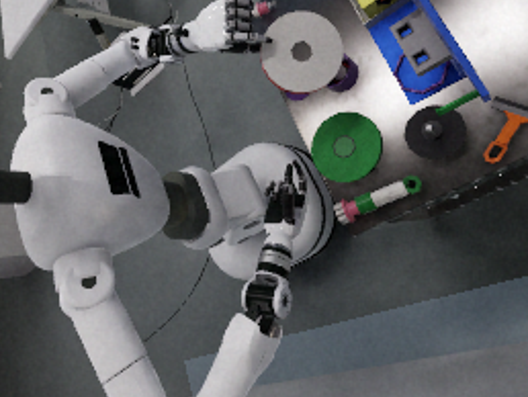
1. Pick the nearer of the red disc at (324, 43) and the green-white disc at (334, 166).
the red disc
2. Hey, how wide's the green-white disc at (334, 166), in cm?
13.8 cm
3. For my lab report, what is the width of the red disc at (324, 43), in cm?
14.1 cm
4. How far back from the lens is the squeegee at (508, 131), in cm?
56.0 cm
